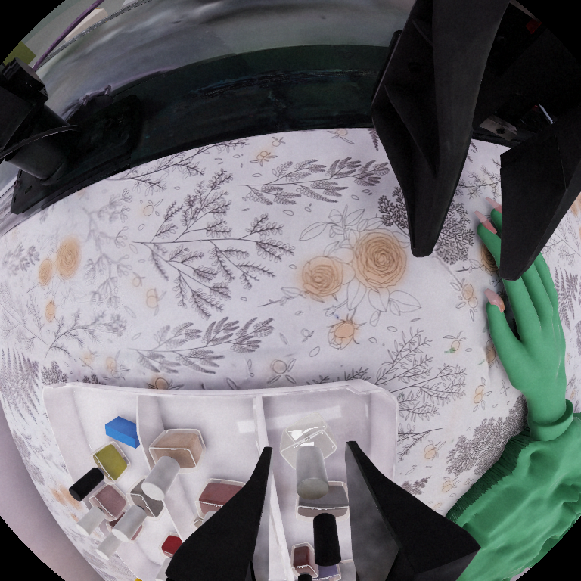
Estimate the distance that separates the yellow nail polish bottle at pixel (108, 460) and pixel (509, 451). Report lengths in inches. My estimate is 14.1 in.
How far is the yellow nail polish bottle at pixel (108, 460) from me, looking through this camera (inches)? The depth is 5.2 in.
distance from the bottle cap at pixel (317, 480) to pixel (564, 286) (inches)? It's about 12.3 in.
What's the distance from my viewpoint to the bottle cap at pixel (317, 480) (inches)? I'd say 3.6 in.
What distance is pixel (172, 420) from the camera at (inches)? About 6.2 in from the camera.
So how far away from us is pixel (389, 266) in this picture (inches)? Depth: 6.4 in.
